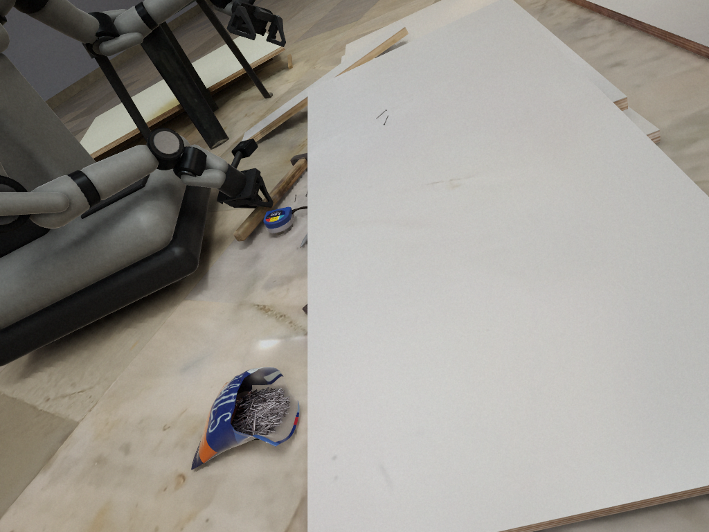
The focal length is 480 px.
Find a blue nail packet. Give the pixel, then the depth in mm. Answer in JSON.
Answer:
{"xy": [262, 420], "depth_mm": 640}

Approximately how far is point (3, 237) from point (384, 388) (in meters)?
0.899

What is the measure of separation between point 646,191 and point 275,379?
537mm

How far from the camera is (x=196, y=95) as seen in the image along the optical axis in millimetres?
1614

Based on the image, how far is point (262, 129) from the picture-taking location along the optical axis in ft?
4.885

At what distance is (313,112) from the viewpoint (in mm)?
1120

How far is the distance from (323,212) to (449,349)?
378 mm

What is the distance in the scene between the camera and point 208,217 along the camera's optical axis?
1249mm

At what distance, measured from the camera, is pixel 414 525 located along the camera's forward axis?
447mm

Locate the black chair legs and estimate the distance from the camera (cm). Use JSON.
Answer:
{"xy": [176, 66], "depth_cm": 157.0}

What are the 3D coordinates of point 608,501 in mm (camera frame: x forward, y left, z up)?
(397, -209, -194)

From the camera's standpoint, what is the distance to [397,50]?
3.781ft

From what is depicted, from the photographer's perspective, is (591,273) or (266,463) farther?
(266,463)

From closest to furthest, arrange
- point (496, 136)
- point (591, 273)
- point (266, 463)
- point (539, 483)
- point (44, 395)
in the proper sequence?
point (539, 483)
point (591, 273)
point (266, 463)
point (496, 136)
point (44, 395)

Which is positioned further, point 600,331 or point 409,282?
point 409,282

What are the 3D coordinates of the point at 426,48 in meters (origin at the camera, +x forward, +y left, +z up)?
(1.095, -0.164, 0.492)

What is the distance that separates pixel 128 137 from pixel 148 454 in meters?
1.718

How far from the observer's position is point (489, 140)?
2.555 feet

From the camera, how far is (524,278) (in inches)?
22.69

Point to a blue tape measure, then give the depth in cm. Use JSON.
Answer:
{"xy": [272, 219], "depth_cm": 100.5}
